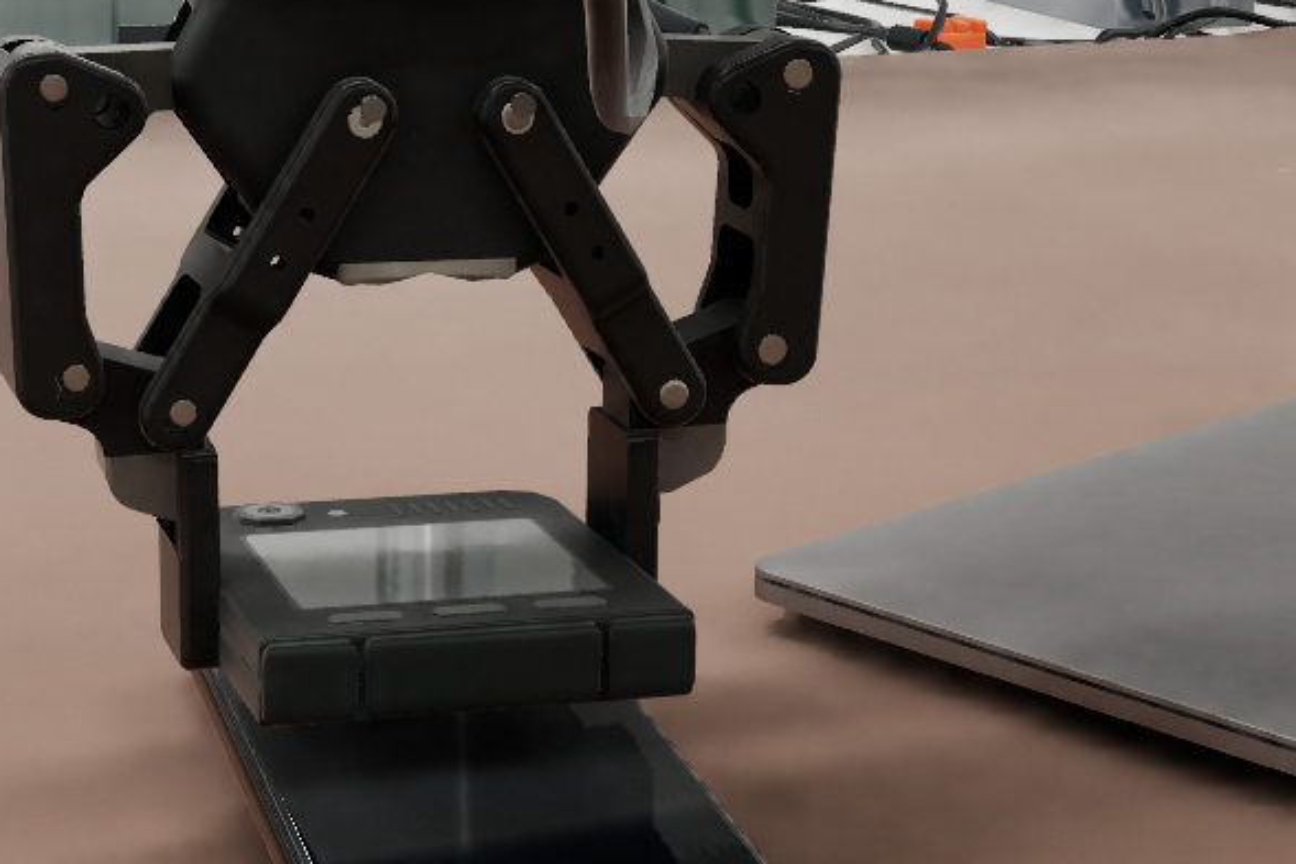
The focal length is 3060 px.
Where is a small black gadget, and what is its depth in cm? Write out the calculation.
Position in the image: (350, 640)
Opposite edges: (217, 619), (662, 584)
Size in the image = √((662 − 217)² + (619 − 584)²) = 446 px
Real size ≈ 7.4 cm
Distance = focal length × real size ÷ size in the image = 3060 × 7.4 ÷ 446 = 50.8 cm
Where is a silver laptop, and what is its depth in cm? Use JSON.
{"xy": [982, 585], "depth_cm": 59.6}
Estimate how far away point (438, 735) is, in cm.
52.0
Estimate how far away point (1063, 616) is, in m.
0.578
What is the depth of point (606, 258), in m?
0.505
